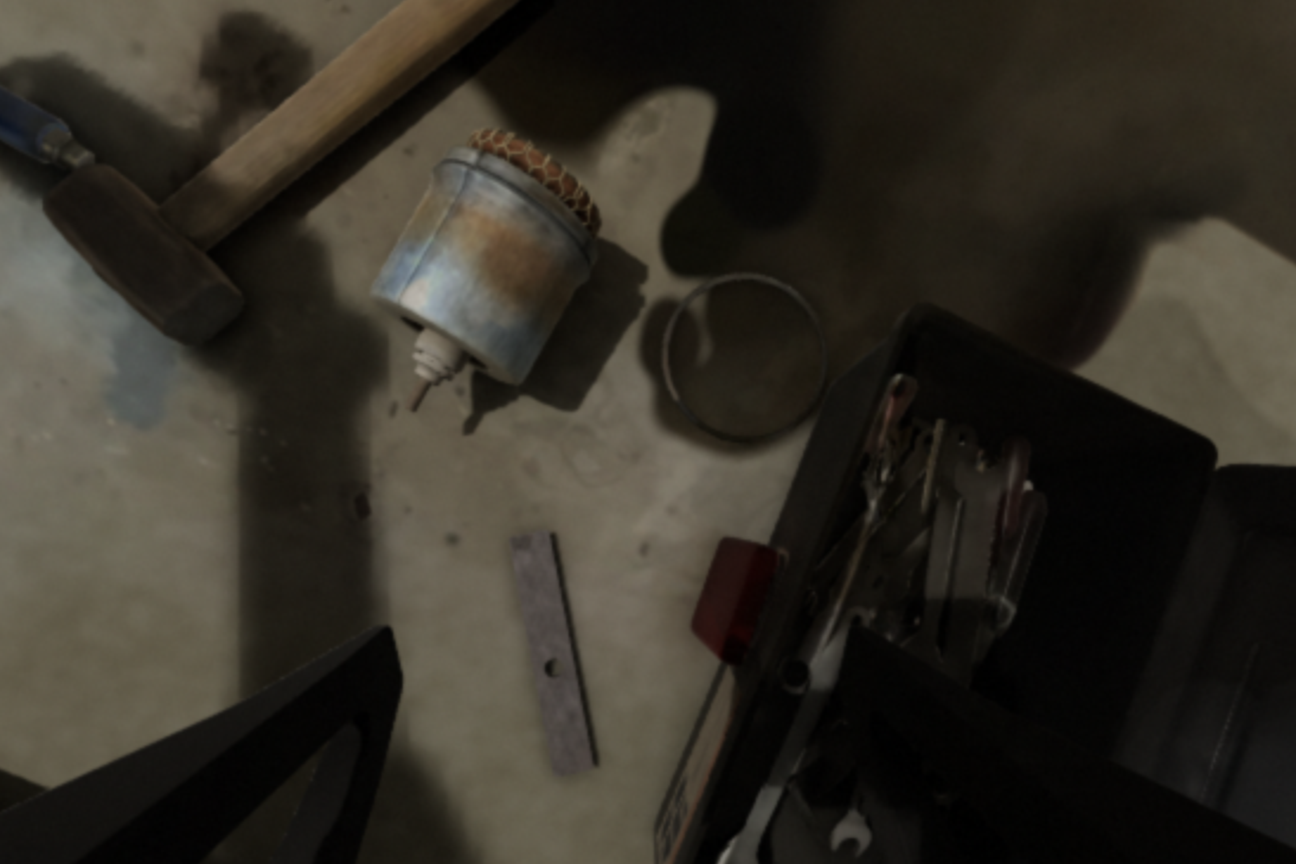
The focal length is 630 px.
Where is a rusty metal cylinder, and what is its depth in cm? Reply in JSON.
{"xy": [458, 292], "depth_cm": 29.2}
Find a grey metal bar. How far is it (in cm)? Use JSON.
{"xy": [562, 727], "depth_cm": 37.1}
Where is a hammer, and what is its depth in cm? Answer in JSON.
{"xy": [133, 256], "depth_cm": 32.4}
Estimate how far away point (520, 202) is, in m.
0.292
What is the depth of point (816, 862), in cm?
38.7
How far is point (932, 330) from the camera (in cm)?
30.8
